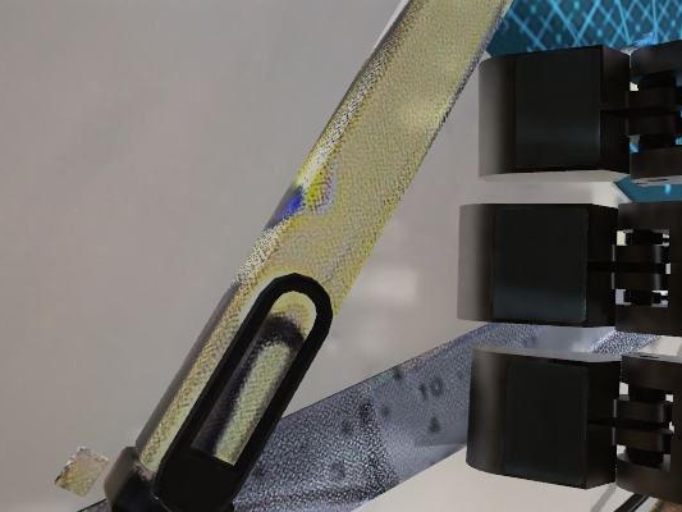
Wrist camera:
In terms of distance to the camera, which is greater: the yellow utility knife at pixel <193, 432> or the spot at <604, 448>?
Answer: The spot at <604, 448> sits farther back.
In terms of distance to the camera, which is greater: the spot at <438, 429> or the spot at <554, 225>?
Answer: The spot at <438, 429> sits farther back.
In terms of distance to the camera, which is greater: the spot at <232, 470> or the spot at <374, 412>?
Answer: The spot at <374, 412> sits farther back.
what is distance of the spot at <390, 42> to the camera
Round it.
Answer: That's 5 inches.
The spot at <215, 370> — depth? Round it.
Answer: Maybe 4 inches.
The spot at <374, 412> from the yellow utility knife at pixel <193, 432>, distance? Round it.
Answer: I'd say 2 inches.
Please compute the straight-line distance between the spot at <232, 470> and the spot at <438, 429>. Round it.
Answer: Best guess: 2 inches.
